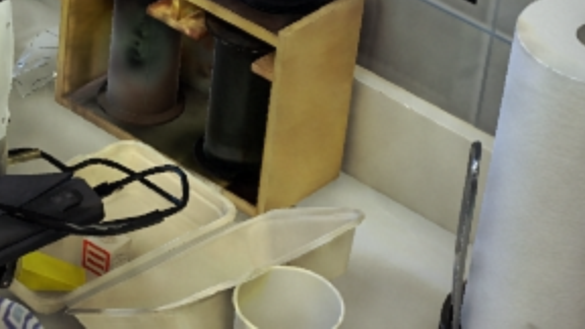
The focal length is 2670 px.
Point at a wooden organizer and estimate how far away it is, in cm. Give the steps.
Location: (297, 114)
Endpoints: (61, 13), (347, 115)
Size in pixels = √((347 − 61)² + (115 − 13)²) = 304 px
Real size ≈ 28.2 cm
Depth = focal length × real size ÷ size in pixels = 2670 × 28.2 ÷ 304 = 247.7 cm
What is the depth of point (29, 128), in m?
2.499
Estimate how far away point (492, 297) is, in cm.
215.4
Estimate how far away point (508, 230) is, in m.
2.116
